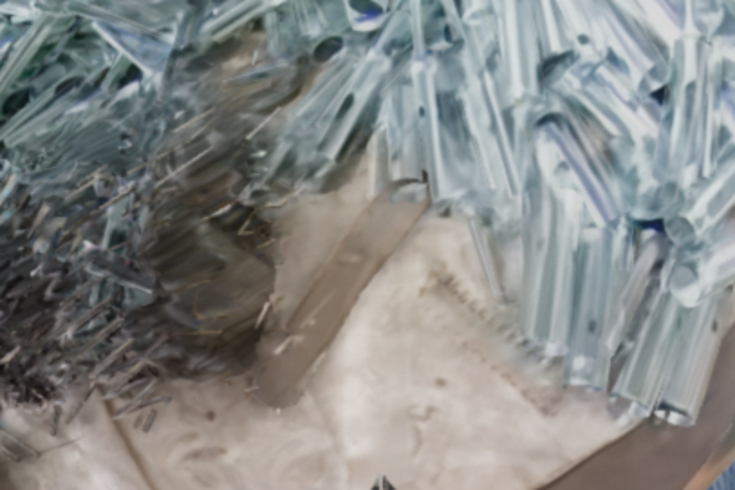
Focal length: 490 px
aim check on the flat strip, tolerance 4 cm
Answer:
No
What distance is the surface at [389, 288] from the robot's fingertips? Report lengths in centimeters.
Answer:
Measured at the fingertips, my distance to the surface at [389, 288] is 9.1 cm.
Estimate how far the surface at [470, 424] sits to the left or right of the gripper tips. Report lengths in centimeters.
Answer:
For the fingers to line up with the surface at [470, 424], the hand should shift 3.8 cm right.
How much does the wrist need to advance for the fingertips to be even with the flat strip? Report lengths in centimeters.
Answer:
Projected onto the approach axis, the distance from the fingertips to the flat strip comes to 7.5 cm.
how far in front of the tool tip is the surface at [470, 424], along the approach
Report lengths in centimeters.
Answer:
Depth-wise, along the approach, the surface at [470, 424] lies in front of the fingers by 4.7 cm.
